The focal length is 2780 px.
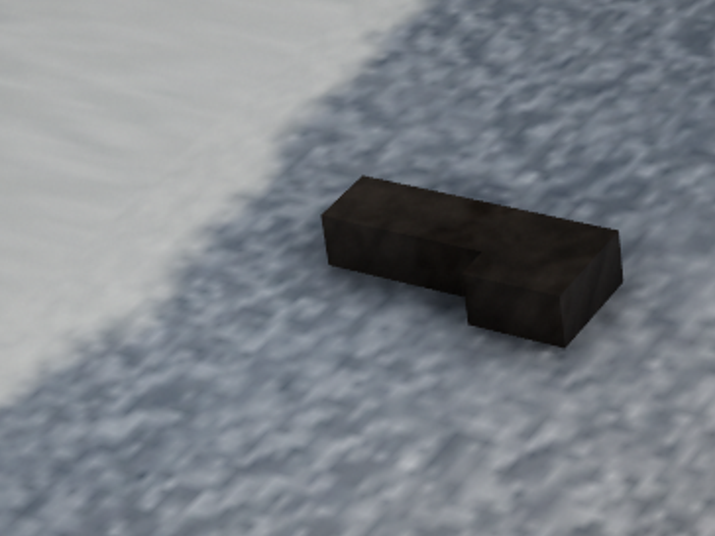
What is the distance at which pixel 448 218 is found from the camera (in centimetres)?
41.0

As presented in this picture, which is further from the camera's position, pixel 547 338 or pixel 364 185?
pixel 364 185

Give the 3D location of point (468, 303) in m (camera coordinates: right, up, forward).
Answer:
(0.016, -0.005, 0.400)

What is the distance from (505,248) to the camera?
402mm

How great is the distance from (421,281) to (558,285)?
0.090ft

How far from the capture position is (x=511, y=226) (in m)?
0.406

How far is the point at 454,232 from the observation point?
407mm

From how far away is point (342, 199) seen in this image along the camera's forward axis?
41.9cm

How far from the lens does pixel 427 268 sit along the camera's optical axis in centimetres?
41.0

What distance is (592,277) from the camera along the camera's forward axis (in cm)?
39.8

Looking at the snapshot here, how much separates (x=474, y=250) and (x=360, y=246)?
0.81 inches

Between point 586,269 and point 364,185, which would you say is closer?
point 586,269

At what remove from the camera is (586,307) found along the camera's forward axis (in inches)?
15.66

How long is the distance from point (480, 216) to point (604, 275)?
0.021 m

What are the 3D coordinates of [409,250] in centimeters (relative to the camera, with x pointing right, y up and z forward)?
(0.8, 0.3, 41.0)
